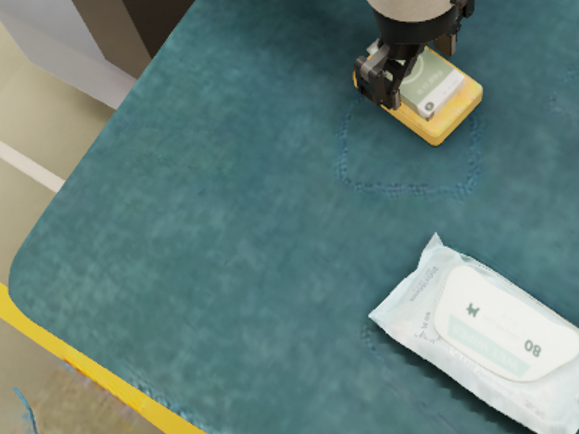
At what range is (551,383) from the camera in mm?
874

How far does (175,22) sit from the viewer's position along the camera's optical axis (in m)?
1.403

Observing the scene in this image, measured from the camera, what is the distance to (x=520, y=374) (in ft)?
2.857

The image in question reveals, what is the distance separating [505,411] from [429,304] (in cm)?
11.2

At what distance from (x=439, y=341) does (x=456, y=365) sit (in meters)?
0.025

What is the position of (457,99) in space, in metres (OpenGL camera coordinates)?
(0.165, 0.116, -1.010)

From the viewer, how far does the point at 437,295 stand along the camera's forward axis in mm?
916

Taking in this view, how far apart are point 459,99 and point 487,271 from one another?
185 mm

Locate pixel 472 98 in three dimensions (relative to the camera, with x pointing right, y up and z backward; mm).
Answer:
(179, 117, -1008)

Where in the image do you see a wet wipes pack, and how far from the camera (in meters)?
[549, 354], 0.874 meters

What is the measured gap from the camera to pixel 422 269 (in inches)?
37.09

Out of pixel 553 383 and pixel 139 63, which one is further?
pixel 139 63

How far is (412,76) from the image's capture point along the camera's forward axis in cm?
100.7

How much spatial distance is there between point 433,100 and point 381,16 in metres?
0.150

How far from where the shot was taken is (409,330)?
91.3cm

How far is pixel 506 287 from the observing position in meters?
0.914

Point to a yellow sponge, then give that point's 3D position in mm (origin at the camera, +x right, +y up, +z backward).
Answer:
[452, 111], at (159, 104, -1006)

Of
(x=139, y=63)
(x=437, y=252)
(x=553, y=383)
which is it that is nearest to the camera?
(x=553, y=383)

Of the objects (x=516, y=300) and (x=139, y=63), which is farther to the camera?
(x=139, y=63)
